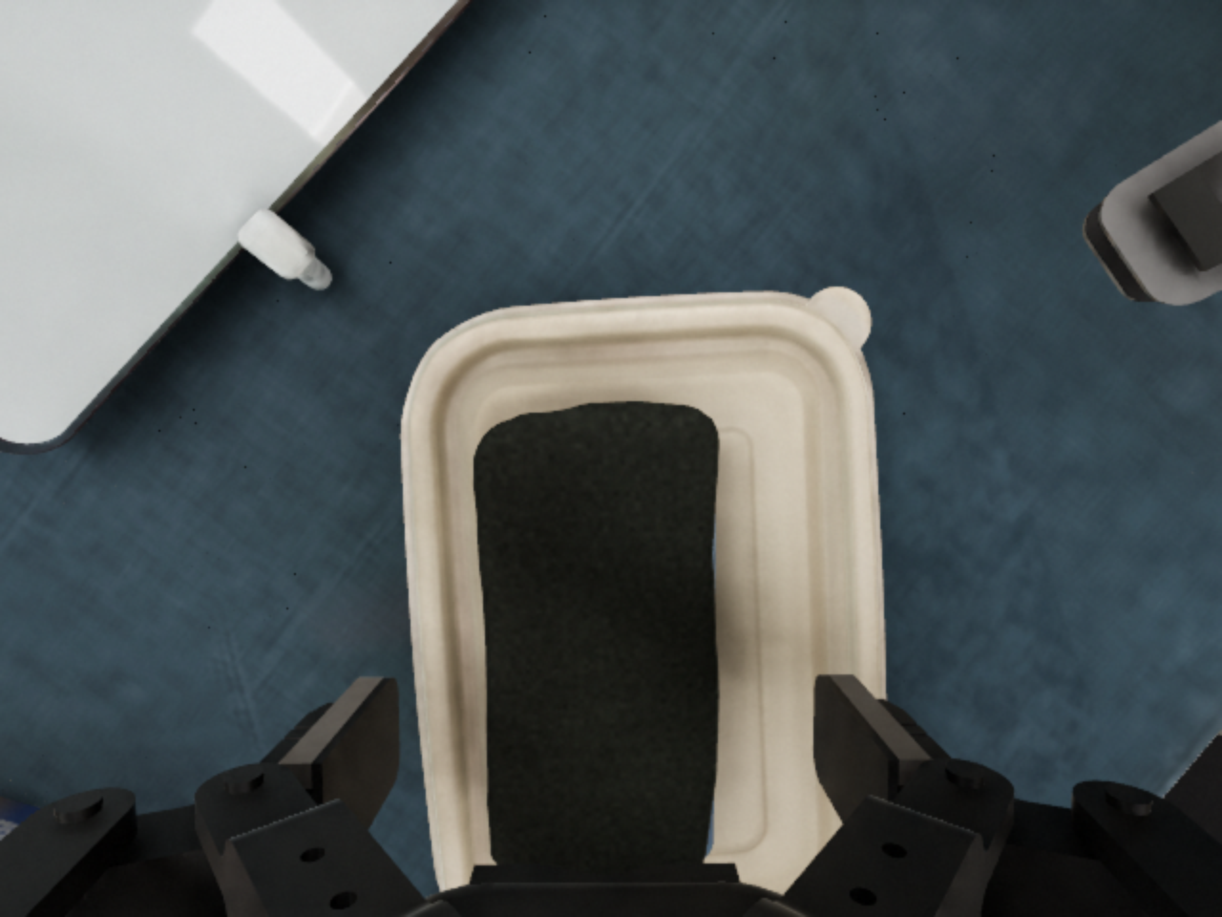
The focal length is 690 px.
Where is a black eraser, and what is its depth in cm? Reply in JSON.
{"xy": [569, 488], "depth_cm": 15.4}
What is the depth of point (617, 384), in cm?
17.7
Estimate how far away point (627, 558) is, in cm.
15.7
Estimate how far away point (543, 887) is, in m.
0.077
